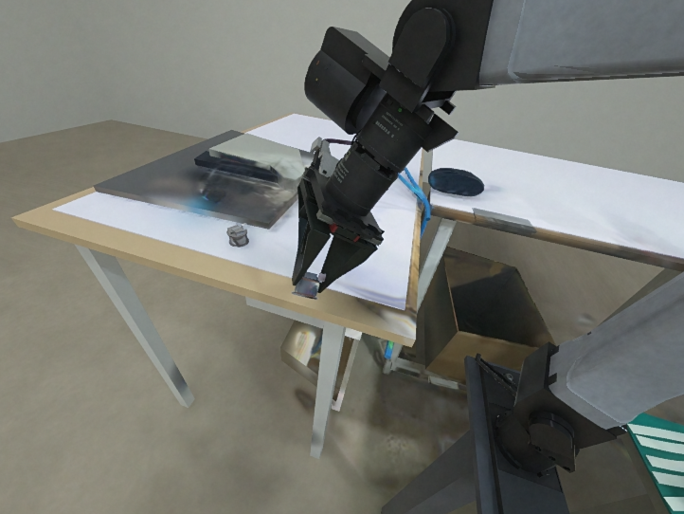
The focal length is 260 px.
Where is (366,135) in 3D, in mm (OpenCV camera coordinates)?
(22, -113, 242)

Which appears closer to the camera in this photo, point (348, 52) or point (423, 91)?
point (423, 91)

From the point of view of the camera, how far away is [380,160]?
0.792 ft

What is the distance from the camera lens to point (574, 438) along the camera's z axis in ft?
0.824

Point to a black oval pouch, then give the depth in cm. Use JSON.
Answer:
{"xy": [472, 185], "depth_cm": 63.6}

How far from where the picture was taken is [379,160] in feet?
0.792

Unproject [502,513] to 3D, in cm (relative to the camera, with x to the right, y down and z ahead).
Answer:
(17.3, 27.6, 28.4)

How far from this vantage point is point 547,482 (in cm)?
30.9

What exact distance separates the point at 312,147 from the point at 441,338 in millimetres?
805

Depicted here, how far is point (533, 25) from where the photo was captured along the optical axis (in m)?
0.150

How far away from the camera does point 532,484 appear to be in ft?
1.001

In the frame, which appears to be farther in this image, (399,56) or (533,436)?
(533,436)

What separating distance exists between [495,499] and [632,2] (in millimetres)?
437

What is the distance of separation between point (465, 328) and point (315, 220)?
117.7 cm

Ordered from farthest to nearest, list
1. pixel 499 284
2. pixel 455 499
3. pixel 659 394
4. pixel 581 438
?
pixel 499 284
pixel 455 499
pixel 581 438
pixel 659 394

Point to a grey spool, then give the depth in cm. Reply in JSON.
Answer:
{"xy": [312, 284], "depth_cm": 29.1}

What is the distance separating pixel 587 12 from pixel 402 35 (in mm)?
99

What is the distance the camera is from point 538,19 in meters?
0.148

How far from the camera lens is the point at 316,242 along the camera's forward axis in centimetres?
25.7
